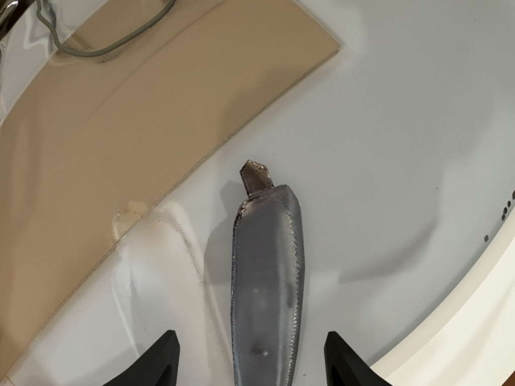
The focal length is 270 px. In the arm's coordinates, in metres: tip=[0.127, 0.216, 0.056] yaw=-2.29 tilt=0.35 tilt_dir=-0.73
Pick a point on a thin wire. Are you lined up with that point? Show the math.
Thin wire: pixel (151, 21)
Where the gripper would land: (251, 330)
Gap right in the image ≈ -0.055 m
Gap up in the image ≈ 0.158 m
Image right, in the arm's axes = (cos(yaw), sin(yaw)) = (cos(-2.29), sin(-2.29)) = (-0.659, -0.752)
Image up, in the arm's axes = (-sin(yaw), cos(yaw)) = (0.752, -0.659)
Move = gap right · image right + gap up · image up = -0.055 · (-0.659, -0.752) + 0.158 · (0.752, -0.659) = (0.155, -0.063) m
Target = tip + move = (0.127, 0.216) + (0.155, -0.063) = (0.282, 0.153) m
Distance to move = √(0.155² + (-0.063)²) = 0.167 m
Lined up (within 0.02 m)? 0.167 ≥ 0.02, so no
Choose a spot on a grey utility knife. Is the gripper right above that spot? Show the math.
Grey utility knife: pixel (267, 288)
Where the gripper would land: (251, 330)
Gap right in the image ≈ 0.007 m
Gap up in the image ≈ 0.022 m
Image right, in the arm's axes = (cos(yaw), sin(yaw)) = (cos(-2.29), sin(-2.29)) = (-0.659, -0.752)
Image up, in the arm's axes = (-sin(yaw), cos(yaw)) = (0.752, -0.659)
Move = gap right · image right + gap up · image up = 0.007 · (-0.659, -0.752) + 0.022 · (0.752, -0.659) = (0.012, -0.020) m
Target = tip + move = (0.127, 0.216) + (0.012, -0.020) = (0.139, 0.196) m
Distance to move = √(0.012² + (-0.020)²) = 0.023 m
Lined up (within 0.02 m)? 0.023 ≥ 0.02, so no
